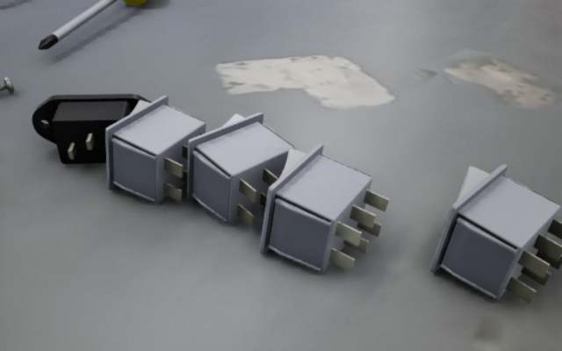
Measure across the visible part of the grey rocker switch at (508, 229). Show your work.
Actual span ≈ 3.3 cm
Edges: (481, 292), (527, 187)
Span in pixels = sqrt((527 - 481)^2 + (292 - 187)^2) = 115 px
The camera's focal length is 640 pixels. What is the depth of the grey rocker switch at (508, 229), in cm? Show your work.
Distance from the camera = focal length * actual span / span in pixels = 640 * 3.3 / 115 = 18.4 cm
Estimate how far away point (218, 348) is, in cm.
16.0
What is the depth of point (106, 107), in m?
0.231
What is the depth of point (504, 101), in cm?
28.6
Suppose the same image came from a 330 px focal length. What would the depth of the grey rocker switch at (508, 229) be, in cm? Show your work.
Distance from the camera = focal length * actual span / span in pixels = 330 * 3.3 / 115 = 9.5 cm
